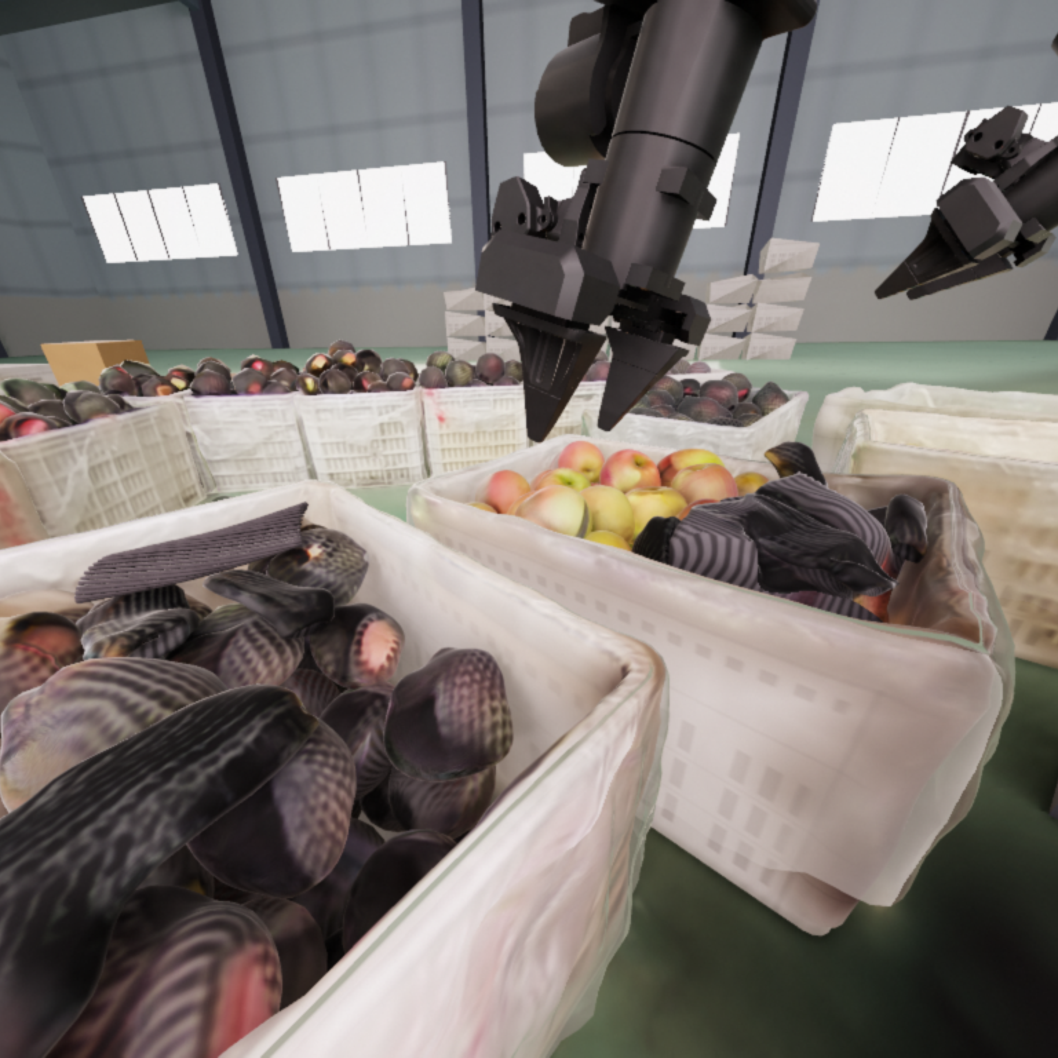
What width must the gripper clear to close on the dark rounded fruit near 442,733 (m)? Round it. 0.08 metres
